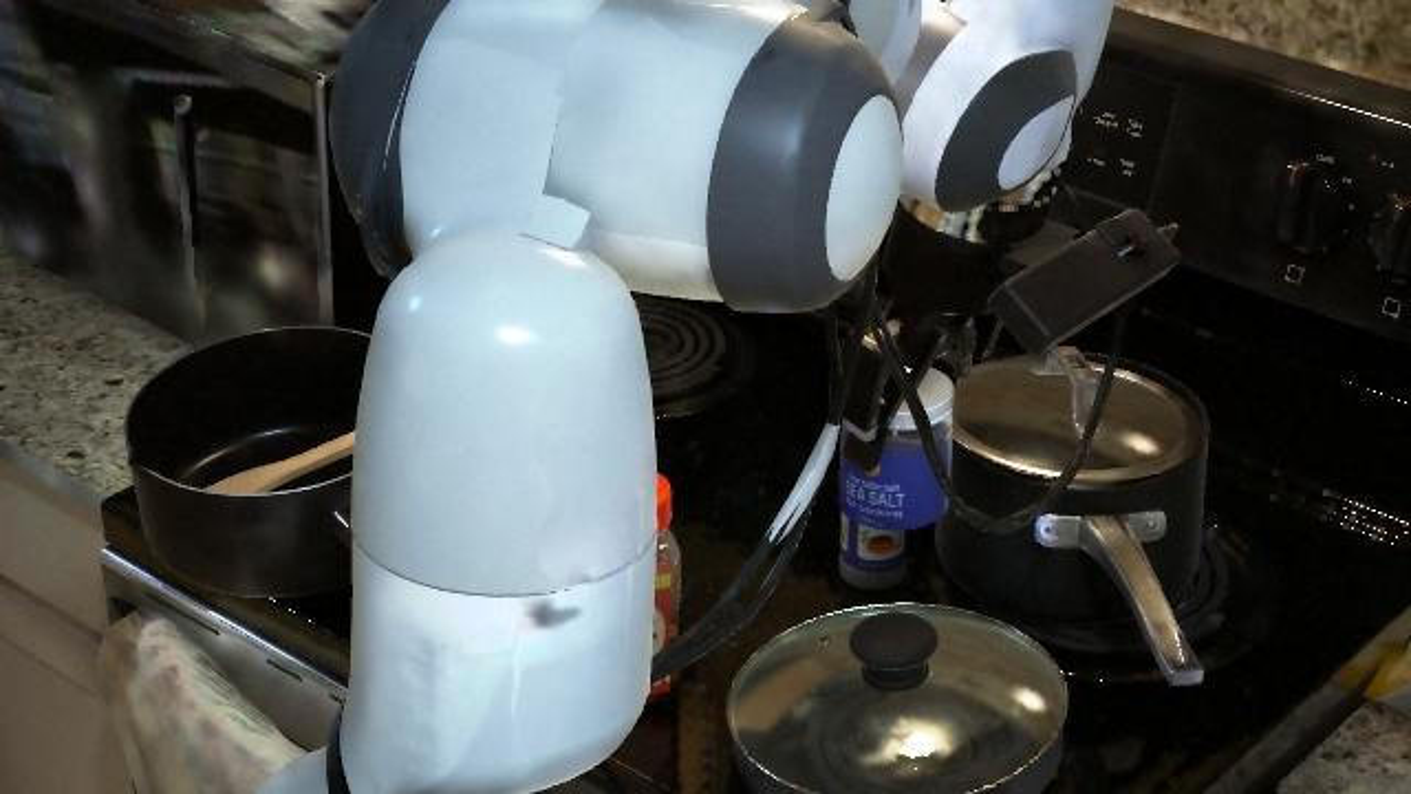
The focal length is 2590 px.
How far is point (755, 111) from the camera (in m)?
0.889
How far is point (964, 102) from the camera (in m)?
1.267
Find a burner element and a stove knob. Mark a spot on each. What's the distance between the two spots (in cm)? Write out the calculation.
Burner element: at (669, 369), depth ≈ 198.3 cm
Stove knob: at (1293, 201), depth ≈ 171.8 cm
Gap in the image plane ≈ 43.2 cm
Depth gap = 198.3 − 171.8 = 26.5 cm
Straight-line distance = √(gap in the image plane² + depth gap²) = √(43.2² + 26.5²) = 50.7 cm
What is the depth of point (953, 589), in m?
1.743
